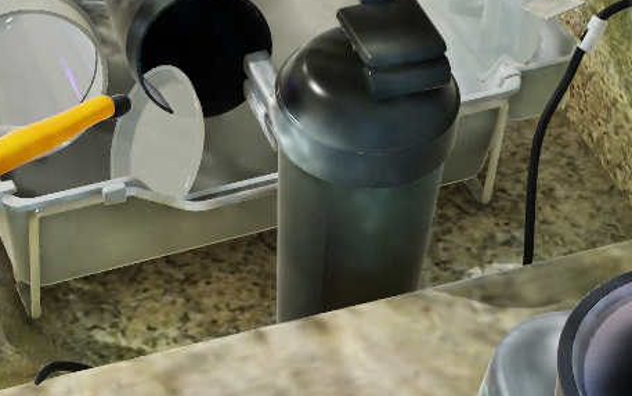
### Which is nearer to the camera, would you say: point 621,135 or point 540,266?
Point 540,266

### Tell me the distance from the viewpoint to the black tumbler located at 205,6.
Around 115.5 centimetres

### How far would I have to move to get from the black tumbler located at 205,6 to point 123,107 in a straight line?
Around 14.0 centimetres

